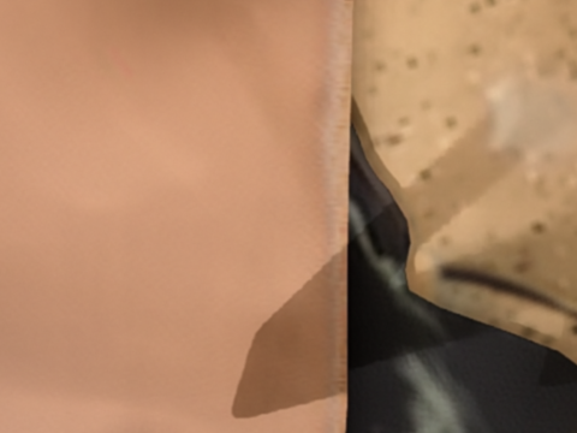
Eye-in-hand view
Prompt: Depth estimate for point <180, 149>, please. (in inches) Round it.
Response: ~4 inches.

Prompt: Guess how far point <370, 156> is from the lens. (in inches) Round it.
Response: ~5 inches.

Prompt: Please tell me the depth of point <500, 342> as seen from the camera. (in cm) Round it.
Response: ~12 centimeters.

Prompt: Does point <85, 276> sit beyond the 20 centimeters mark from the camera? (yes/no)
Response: No.

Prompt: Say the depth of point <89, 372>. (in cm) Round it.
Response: ~12 centimeters.

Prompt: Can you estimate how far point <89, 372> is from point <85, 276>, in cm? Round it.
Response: ~2 centimeters.

